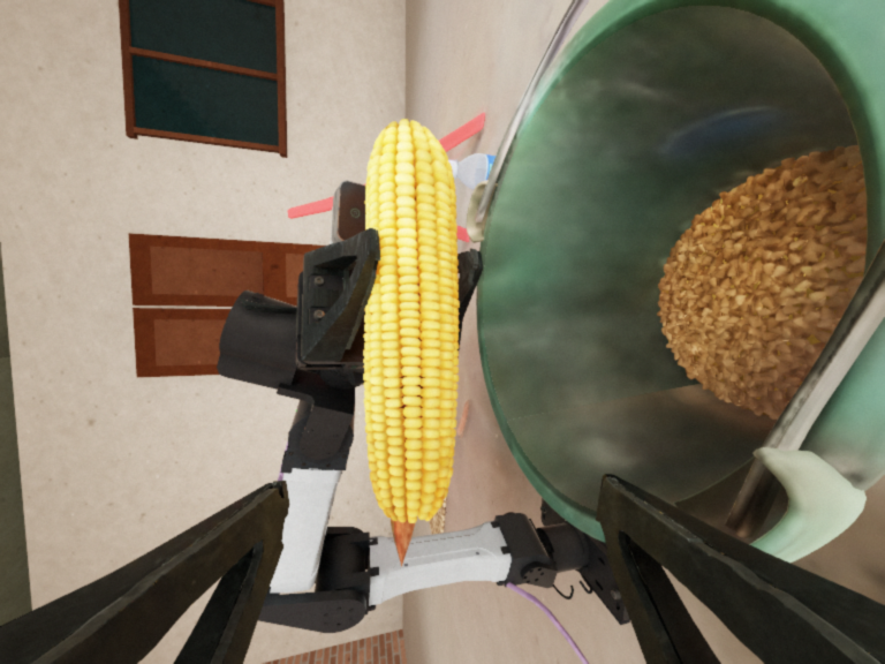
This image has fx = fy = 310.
As far as I can tell, point 373,293 is 144 mm from the camera.
As far as I can tell, point 642,475 is 221 mm from the camera.
As far as I can tell, point 312,318 is 171 mm from the camera.
